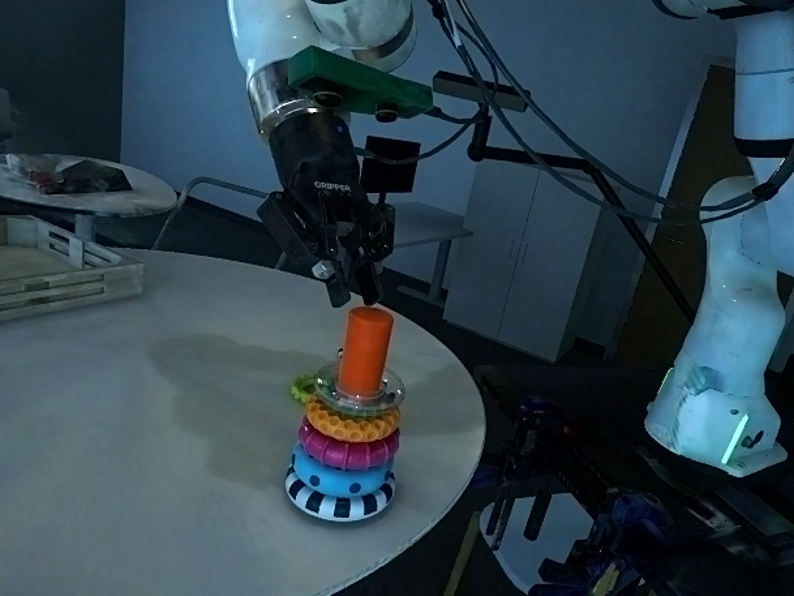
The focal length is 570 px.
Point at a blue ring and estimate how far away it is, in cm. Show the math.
Pixel: (307, 470)
Edges: (292, 463), (388, 479)
Apparent size = √((388 - 292)² + (479 - 463)²) = 97 px
Physical size ≈ 9.0 cm
Depth = focal length · physical size / apparent size = 570 · 9.0 / 97 = 52.9 cm
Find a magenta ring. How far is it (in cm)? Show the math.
Pixel: (364, 453)
Edges: (298, 439), (396, 451)
Apparent size = √((396 - 298)² + (451 - 439)²) = 99 px
Physical size ≈ 9.1 cm
Depth = focal length · physical size / apparent size = 570 · 9.1 / 99 = 52.4 cm
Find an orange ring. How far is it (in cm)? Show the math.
Pixel: (333, 424)
Edges: (306, 413), (396, 428)
Apparent size = √((396 - 306)² + (428 - 413)²) = 91 px
Physical size ≈ 8.2 cm
Depth = focal length · physical size / apparent size = 570 · 8.2 / 91 = 51.4 cm
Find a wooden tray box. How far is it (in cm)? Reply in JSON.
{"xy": [20, 261], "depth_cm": 90.9}
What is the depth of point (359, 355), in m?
0.505
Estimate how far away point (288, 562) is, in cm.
47.5
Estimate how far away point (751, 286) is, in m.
0.773
